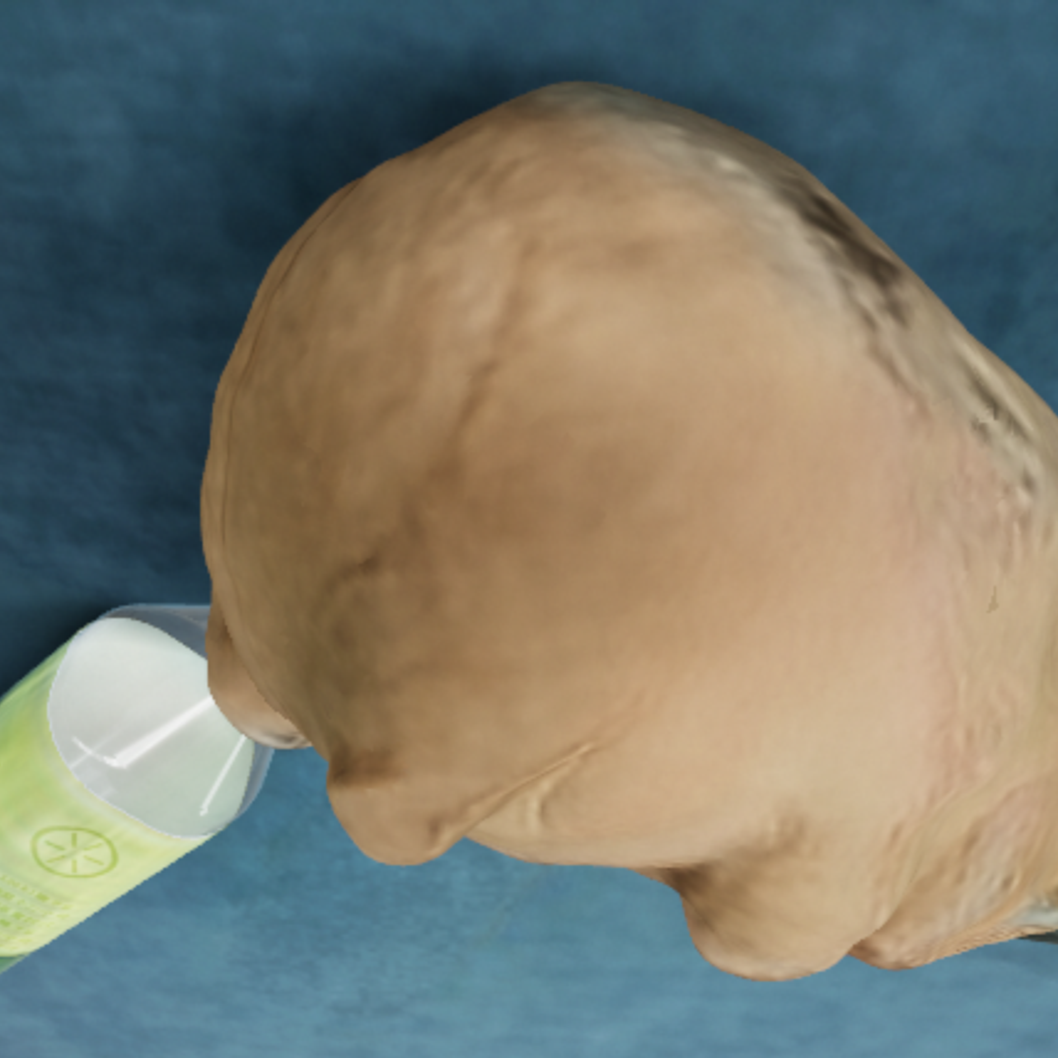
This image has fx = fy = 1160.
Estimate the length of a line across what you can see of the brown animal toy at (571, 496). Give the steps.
Real span ≈ 17.1 cm
Edge pixels: (299, 228), (1017, 936)
Span in pixels = √((1017 − 299)² + (936 − 228)²) = 1008 px
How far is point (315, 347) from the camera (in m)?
0.160
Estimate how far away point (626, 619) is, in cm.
14.8
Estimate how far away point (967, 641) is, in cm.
16.7
